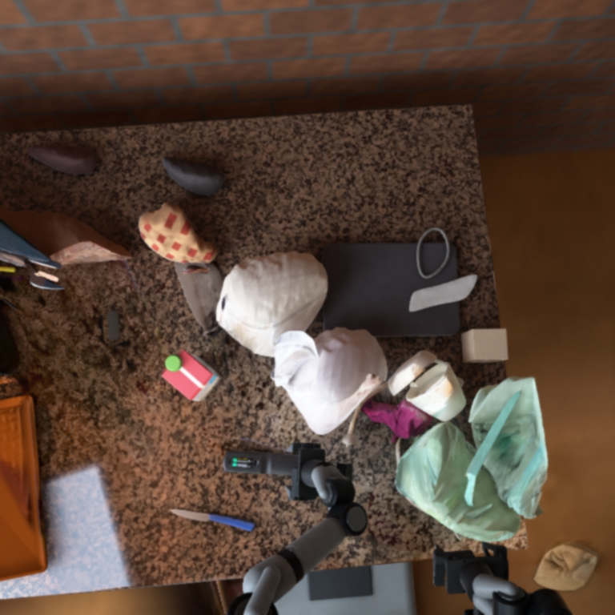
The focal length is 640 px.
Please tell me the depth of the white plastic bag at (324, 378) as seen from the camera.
It's roughly 1.35 meters from the lens.

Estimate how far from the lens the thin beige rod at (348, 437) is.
The depth is 1.49 meters.

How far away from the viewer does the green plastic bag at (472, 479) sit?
That's 1.32 meters.

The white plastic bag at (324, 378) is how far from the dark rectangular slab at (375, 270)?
Straight line: 0.35 meters.

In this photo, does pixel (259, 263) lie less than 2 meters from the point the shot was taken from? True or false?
true

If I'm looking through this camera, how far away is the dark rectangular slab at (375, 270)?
That's 1.57 meters.

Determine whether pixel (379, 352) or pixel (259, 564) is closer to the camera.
Pixel (259, 564), it seems.

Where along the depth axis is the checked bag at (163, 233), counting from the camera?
Close to 1.49 meters.

